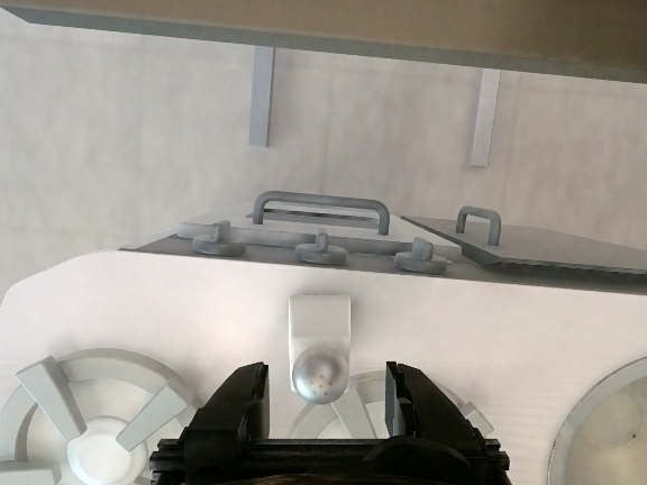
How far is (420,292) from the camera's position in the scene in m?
0.261

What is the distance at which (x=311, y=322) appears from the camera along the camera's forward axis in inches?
8.62

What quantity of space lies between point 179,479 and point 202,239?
0.632ft

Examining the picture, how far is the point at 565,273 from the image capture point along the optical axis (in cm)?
35.3

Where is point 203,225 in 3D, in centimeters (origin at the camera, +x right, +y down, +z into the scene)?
(-9.6, -1.4, 35.2)

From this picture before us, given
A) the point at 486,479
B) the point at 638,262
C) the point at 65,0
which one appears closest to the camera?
the point at 486,479

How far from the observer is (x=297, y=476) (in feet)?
0.342

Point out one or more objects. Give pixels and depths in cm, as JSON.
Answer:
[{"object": "cupboard door", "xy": [485, 245], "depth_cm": 38.6}, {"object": "white shaker", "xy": [318, 347], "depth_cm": 19.3}, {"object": "oven knob", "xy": [325, 249], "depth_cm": 29.6}]

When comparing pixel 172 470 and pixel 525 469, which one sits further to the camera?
pixel 525 469

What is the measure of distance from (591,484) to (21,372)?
0.391 m

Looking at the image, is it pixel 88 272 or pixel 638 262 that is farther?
pixel 638 262

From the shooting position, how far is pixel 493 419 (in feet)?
0.895

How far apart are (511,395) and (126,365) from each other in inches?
9.09

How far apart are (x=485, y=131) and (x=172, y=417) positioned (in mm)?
641

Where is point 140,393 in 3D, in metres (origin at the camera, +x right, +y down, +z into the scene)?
(-0.110, 0.091, 0.265)

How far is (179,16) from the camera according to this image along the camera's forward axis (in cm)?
15.4

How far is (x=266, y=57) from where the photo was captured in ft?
2.256

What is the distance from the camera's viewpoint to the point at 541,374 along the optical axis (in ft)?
0.883
